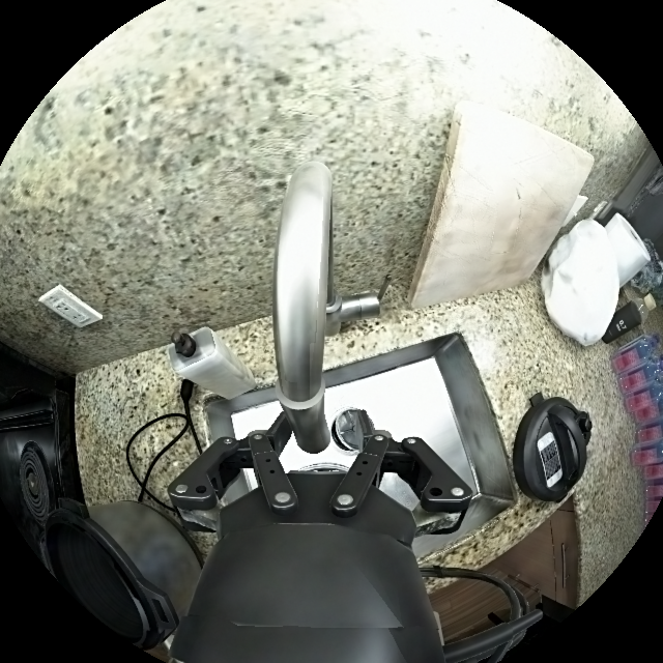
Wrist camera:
What is the projected distance from the fingertips to the wooden cutting board located at column 525, row 194 along the approach direction, in millimetres? Digits only.
134
Still short of the white soap bottle located at column 220, row 378 after the jaws advance 300 mm straight ahead? Answer yes or no.
No.
Please state the horizontal and vertical adjustment that aligns the gripper's axis with the spot at pixel column 162, row 441. Report lengths in millimetres. Digits only. Count right and down as positive.
(-308, +164)
Is the white soap bottle located at column 220, row 378 leftwards compared to the claw? Answer yes or no.
Yes.
Relative to the gripper, where exactly is the spot at pixel column 490, row 120: left/right, above/below, ahead/behind, in millimetres? Digits only. Use signs: + is right and down and forward.
(+186, -304, +39)
